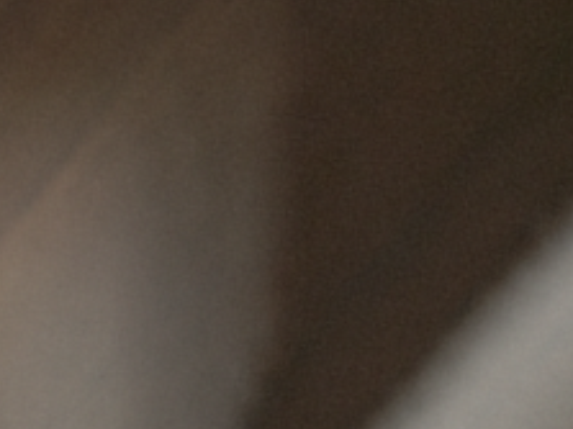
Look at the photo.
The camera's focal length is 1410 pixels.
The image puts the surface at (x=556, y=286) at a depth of 16 centimetres.
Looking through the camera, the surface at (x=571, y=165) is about 15 centimetres away.
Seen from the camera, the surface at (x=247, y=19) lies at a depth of 15 centimetres.
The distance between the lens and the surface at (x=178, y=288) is 16 centimetres.
